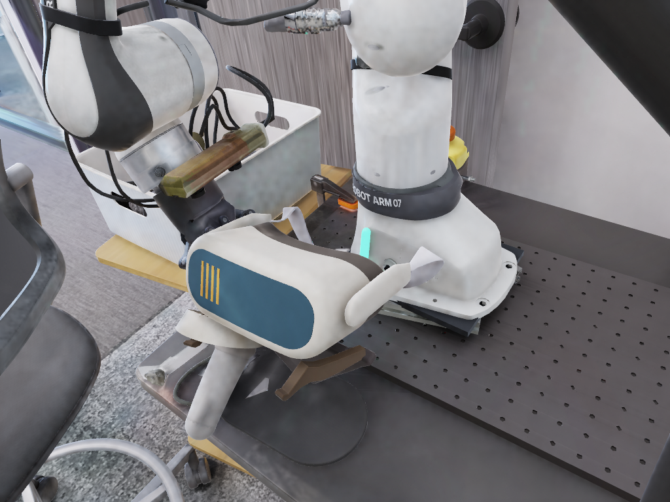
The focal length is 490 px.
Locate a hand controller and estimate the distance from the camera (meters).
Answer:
[209,409], 0.506 meters

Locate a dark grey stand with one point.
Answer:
(300,417)

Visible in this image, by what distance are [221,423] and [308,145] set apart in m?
0.584

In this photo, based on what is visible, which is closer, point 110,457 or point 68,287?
point 110,457

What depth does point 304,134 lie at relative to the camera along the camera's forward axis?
0.946 metres

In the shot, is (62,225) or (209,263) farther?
(62,225)

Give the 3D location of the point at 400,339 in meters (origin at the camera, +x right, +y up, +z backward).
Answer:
(0.081, -0.109, -0.606)

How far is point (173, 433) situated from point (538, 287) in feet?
3.690

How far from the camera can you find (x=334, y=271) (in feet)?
1.380

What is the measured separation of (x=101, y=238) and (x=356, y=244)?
1.796 m

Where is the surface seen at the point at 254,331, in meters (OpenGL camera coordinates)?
(-0.070, -0.069, -0.427)

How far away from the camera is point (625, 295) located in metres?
0.634

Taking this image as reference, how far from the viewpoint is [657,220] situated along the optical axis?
111.5 cm

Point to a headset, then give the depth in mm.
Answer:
(262, 284), 411 mm

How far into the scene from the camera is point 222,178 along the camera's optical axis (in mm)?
802

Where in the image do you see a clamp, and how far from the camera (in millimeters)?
(322, 184), 846 millimeters

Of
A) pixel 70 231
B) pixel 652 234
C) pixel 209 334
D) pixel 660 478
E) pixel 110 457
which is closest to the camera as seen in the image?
pixel 660 478

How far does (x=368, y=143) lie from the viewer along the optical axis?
0.544 meters

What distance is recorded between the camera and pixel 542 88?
1.095 m

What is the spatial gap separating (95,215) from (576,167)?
200.1 cm

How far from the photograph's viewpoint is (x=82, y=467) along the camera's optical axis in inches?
52.29
